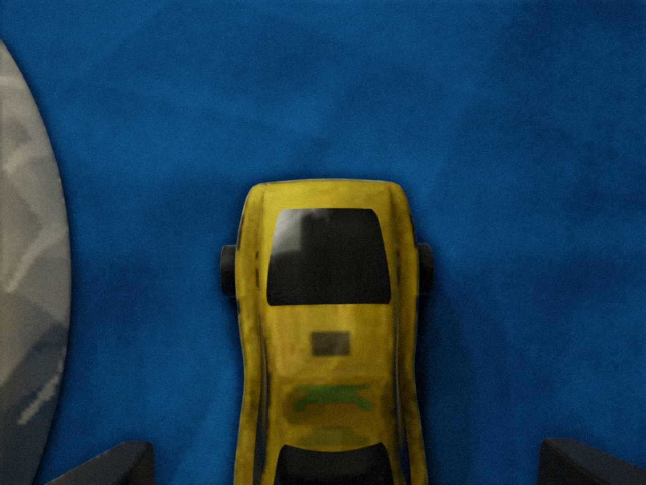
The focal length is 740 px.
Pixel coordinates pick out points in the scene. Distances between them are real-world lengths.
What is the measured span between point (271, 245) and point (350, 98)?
1.64 inches

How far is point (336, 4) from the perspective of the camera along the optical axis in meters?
0.155

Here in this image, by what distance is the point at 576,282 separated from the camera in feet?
0.469

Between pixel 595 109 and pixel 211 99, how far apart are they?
3.07 inches

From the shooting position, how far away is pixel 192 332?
0.139 meters

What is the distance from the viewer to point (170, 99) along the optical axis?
14.9 centimetres

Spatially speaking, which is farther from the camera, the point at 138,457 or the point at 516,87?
the point at 516,87

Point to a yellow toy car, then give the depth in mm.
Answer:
(346, 284), 122 mm

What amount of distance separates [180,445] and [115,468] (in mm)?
43

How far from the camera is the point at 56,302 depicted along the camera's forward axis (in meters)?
0.135

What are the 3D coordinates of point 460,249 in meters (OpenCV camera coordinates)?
(0.026, 0.001, 0.144)

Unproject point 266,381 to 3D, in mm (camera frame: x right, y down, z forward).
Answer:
(-9, 22, 120)

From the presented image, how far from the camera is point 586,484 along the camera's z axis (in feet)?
0.299

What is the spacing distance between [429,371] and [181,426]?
4.6 cm

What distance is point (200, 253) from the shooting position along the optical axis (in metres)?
0.142

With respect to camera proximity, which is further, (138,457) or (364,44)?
(364,44)

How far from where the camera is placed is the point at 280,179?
14.6 cm
